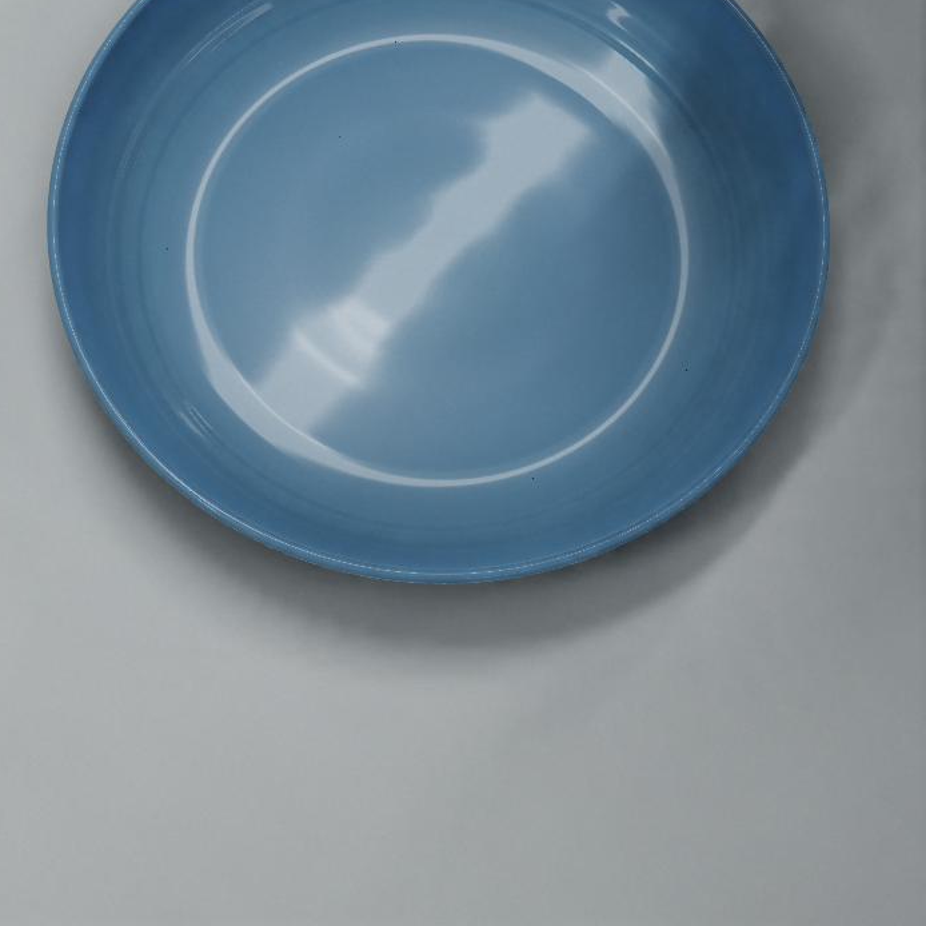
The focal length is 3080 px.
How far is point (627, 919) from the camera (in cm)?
74.2
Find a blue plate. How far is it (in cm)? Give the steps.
Location: (419, 363)
Edge pixels: (48, 242), (829, 242)
Size in pixels = 829 - 48 = 781 px
Physical size: about 19.9 cm
Depth = focal length * physical size / size in pixels = 3080 * 19.9 / 781 = 78.5 cm
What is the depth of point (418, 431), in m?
0.78
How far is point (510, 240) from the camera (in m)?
0.80
